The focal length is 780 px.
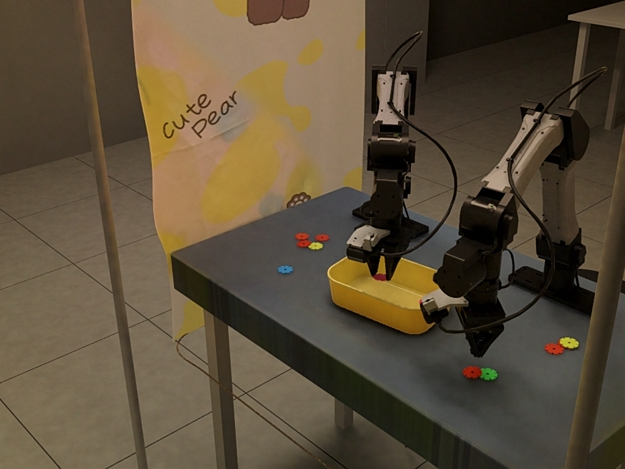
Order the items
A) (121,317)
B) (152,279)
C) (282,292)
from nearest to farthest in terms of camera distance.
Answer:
(282,292)
(121,317)
(152,279)

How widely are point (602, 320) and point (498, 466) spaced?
41.5 centimetres

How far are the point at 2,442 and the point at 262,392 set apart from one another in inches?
31.32

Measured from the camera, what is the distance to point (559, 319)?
1532mm

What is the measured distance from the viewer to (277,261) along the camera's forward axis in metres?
1.76

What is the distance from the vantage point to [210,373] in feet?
6.35

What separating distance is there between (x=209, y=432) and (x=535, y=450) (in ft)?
4.47

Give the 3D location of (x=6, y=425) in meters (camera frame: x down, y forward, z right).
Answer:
(0.588, 2.401, -0.941)

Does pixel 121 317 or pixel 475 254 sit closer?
pixel 475 254

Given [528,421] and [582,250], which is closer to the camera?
[528,421]

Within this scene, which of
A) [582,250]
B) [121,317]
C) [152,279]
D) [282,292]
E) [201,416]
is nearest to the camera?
[582,250]

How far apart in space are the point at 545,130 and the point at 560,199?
200 mm

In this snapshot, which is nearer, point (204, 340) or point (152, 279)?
point (204, 340)

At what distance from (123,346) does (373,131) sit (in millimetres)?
866

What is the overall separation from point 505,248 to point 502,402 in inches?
10.18

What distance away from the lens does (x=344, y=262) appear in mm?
1627

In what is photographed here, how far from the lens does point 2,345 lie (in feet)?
9.14

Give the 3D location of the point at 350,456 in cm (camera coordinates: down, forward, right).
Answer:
(64.3, 226.4, 10.9)

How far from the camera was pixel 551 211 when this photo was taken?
146.7cm

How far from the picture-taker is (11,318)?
294.9 cm

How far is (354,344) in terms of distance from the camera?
1.46 meters

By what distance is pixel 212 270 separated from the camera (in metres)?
1.72

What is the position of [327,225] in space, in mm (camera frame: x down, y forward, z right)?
(-22, 1919, 37)
